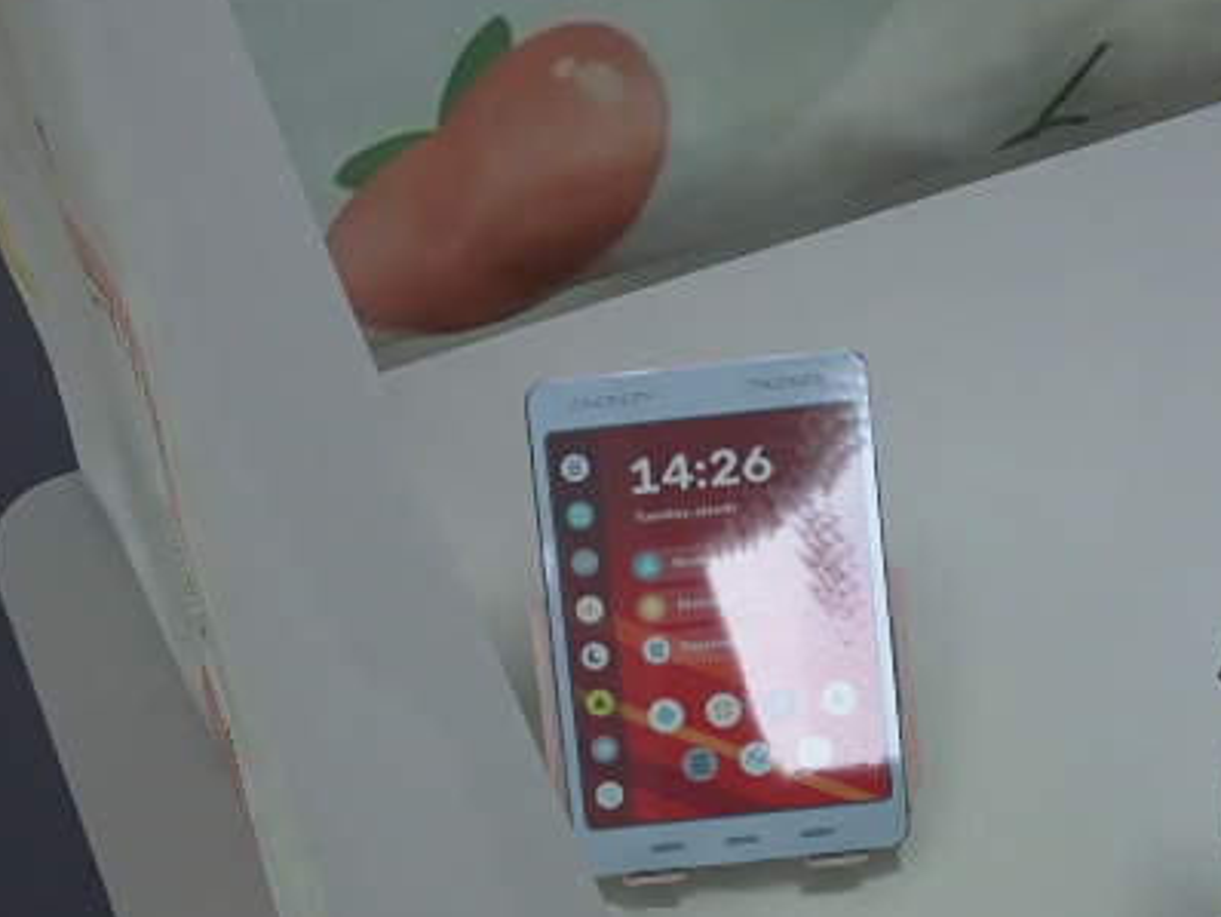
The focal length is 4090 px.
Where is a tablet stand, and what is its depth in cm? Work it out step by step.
Position in the image: (906, 648)
Edge pixels: (895, 561), (916, 797)
Size in the image = √((916 - 895)² + (797 - 561)²) = 237 px
Actual size ≈ 9.6 cm
Distance = focal length × actual size / size in the image = 4090 × 9.6 / 237 = 165.7 cm
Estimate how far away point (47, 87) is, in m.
1.394
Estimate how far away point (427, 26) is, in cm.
170.6
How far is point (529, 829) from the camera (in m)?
0.753
